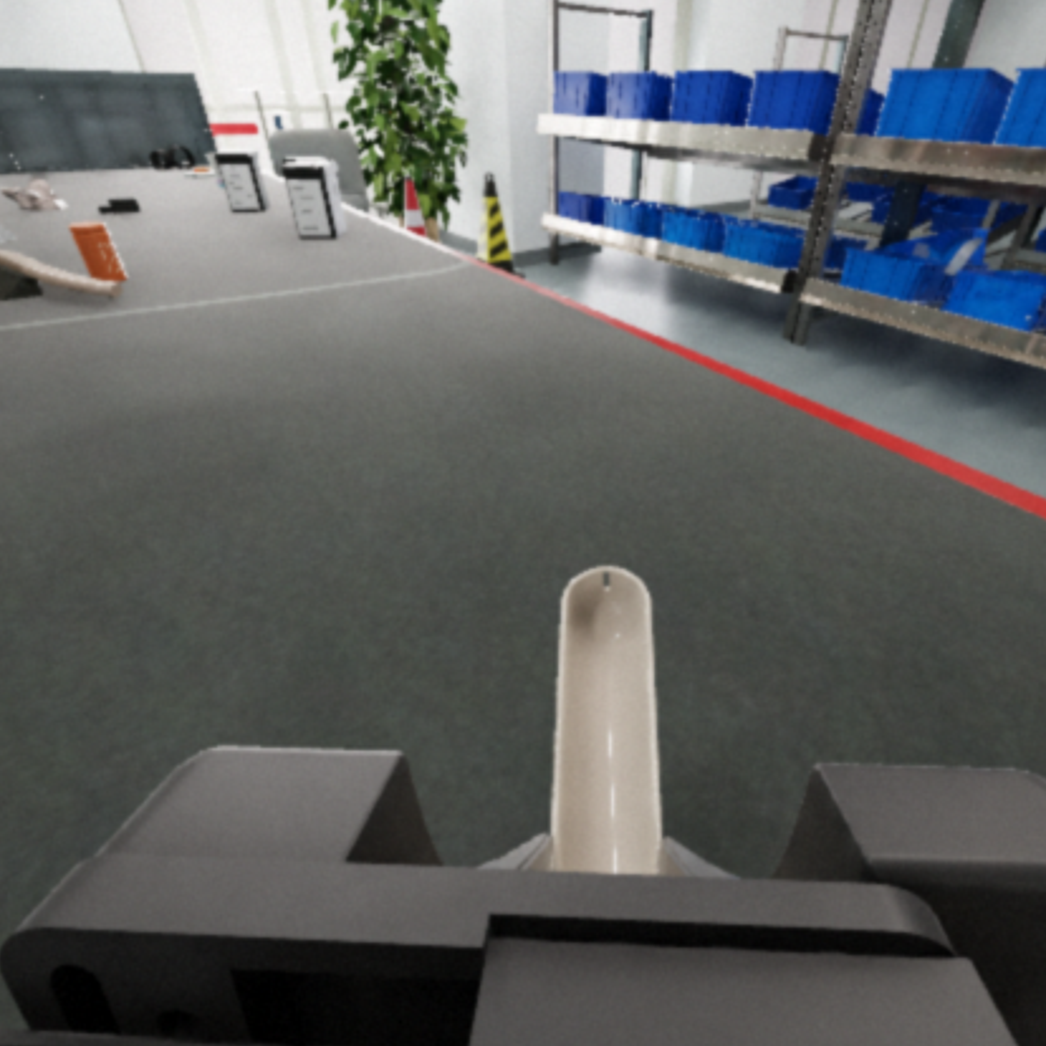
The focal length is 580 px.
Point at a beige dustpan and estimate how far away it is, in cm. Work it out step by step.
Position in the image: (587, 819)
Edge pixels: (556, 720), (656, 720)
Apparent span = 656 − 556 = 100 px
Physical span ≈ 2.8 cm
Distance from the camera = focal length × physical span ÷ apparent span = 580 × 2.8 ÷ 100 = 16.2 cm
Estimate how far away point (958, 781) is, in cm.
4.7
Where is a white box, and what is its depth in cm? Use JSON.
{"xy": [241, 160], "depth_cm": 135.4}
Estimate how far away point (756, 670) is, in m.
0.318
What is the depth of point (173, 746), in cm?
27.5
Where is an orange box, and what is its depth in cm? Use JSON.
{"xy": [87, 238], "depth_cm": 85.7}
